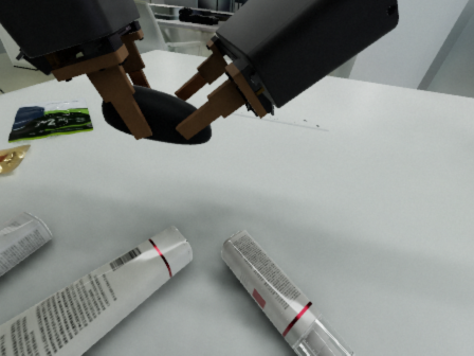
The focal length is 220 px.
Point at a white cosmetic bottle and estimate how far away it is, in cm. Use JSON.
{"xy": [252, 274], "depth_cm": 17.9}
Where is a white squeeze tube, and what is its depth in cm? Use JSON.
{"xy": [58, 326], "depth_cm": 14.2}
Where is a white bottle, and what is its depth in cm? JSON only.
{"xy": [10, 247], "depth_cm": 18.4}
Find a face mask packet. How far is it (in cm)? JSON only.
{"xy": [64, 118], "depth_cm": 40.4}
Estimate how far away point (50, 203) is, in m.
0.254
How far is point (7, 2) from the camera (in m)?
0.092
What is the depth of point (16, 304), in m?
0.172
